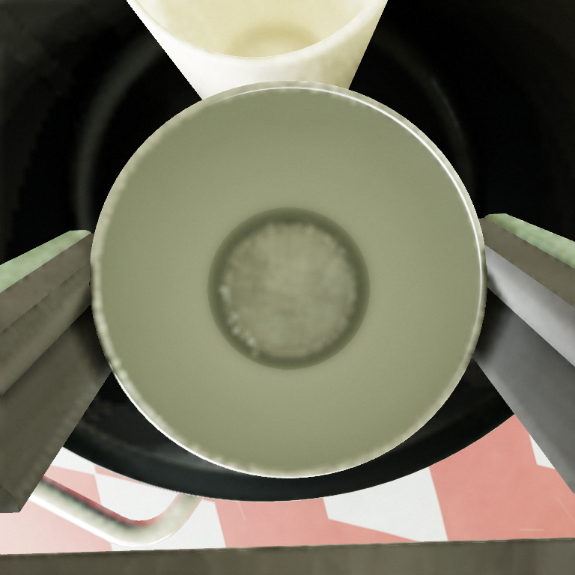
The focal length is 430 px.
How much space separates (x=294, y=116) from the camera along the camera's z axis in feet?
0.272

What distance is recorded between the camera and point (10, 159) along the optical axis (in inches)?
5.38

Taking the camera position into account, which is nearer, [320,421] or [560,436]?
[560,436]

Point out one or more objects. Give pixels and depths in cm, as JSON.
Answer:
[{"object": "steel cup", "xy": [249, 348], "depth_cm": 14.3}]

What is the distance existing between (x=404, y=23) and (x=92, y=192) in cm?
14.4

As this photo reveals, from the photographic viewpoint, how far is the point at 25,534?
17.5cm

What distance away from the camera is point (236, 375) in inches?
4.59

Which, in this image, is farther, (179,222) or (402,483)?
(402,483)

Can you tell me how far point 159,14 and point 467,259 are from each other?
10.3 centimetres

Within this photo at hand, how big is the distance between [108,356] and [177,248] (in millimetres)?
41

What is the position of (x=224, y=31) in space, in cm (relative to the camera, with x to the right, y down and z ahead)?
(-2.4, -9.6, 16.1)

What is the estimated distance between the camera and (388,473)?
0.092 metres

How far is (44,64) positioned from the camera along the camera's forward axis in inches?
5.62

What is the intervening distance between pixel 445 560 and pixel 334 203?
0.110 meters

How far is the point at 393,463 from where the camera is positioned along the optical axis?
9.3 cm

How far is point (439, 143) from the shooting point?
7.05 inches

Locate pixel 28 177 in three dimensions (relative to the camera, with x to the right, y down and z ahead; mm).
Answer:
(-89, -38, 146)

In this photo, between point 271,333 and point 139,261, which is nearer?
point 139,261
